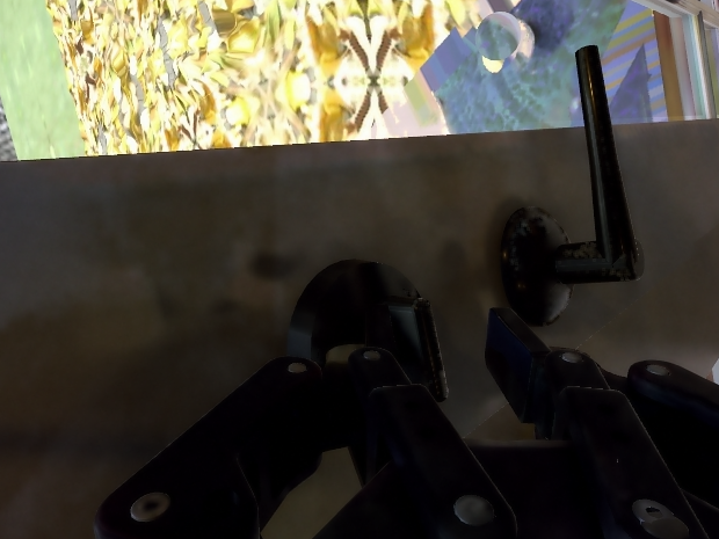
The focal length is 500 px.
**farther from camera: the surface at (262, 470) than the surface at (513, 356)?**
no

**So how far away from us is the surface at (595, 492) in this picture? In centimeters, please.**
7.9cm

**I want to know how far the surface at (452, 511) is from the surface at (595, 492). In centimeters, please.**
2.7cm

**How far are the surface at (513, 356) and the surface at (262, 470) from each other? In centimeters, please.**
8.0cm

